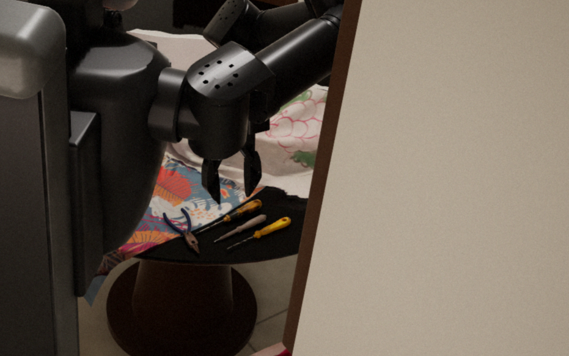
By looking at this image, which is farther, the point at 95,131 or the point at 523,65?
the point at 95,131

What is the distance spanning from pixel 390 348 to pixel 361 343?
0.172ft

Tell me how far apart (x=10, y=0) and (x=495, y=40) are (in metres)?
0.557

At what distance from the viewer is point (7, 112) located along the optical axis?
99.4 centimetres

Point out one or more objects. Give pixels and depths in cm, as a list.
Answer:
- yellow handled screwdriver (278,223): 183.9 cm
- pliers (191,238): 177.6 cm
- tester screwdriver (256,220): 183.8 cm

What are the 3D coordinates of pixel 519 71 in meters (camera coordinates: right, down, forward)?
(0.186, -0.084, 0.701)

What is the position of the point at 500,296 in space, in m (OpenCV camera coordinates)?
(0.194, 0.106, 0.795)

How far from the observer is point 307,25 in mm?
1309

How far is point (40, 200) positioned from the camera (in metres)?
1.069

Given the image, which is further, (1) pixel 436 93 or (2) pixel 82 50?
(2) pixel 82 50

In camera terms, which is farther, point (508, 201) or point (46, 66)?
point (46, 66)

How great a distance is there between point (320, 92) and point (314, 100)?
0.85 inches

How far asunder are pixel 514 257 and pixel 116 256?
3.665ft

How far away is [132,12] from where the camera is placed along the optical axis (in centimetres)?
246.8

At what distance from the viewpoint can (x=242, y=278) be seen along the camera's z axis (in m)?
2.752

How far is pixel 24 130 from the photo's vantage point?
1.006 metres

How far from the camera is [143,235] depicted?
1.779 metres

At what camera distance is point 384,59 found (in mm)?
830
